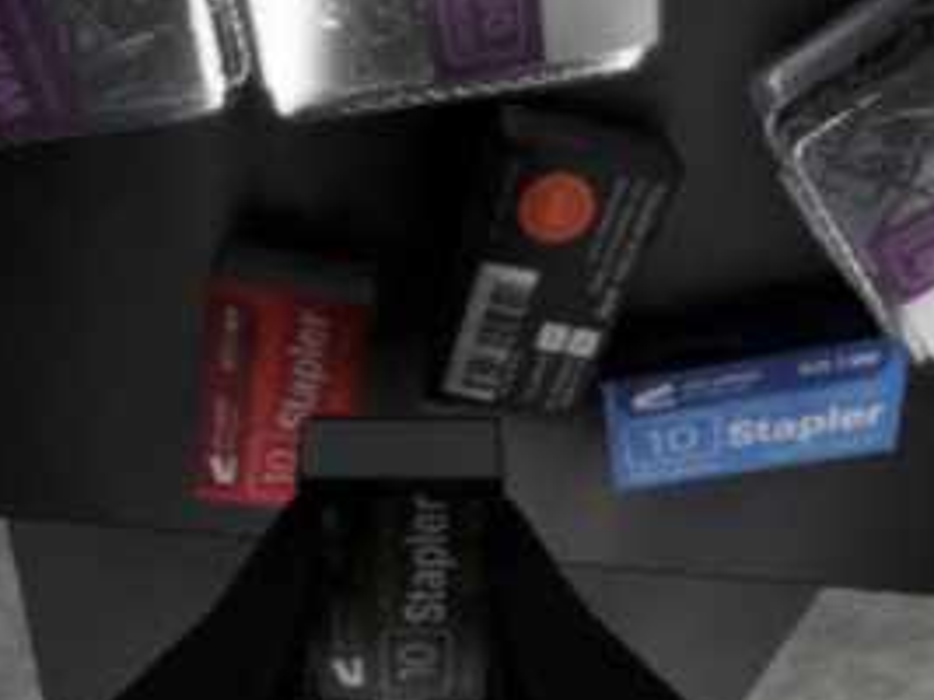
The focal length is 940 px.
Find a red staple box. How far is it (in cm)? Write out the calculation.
Position in the image: (288, 327)
Endpoints: (203, 365), (359, 391)
Span in pixels = sqrt((359 - 203)^2 + (391 - 365)^2) = 158 px
Real span: about 2.7 cm
Distance = focal length * real span / span in pixels = 940 * 2.7 / 158 = 16.1 cm
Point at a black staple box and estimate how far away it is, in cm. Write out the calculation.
Position in the image: (407, 558)
Endpoints: (305, 560), (495, 560)
Span in pixels = 495 - 305 = 190 px
Real span: about 2.7 cm
Distance = focal length * real span / span in pixels = 940 * 2.7 / 190 = 13.4 cm
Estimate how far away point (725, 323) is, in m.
0.167
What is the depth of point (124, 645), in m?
0.772
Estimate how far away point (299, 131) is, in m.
0.147
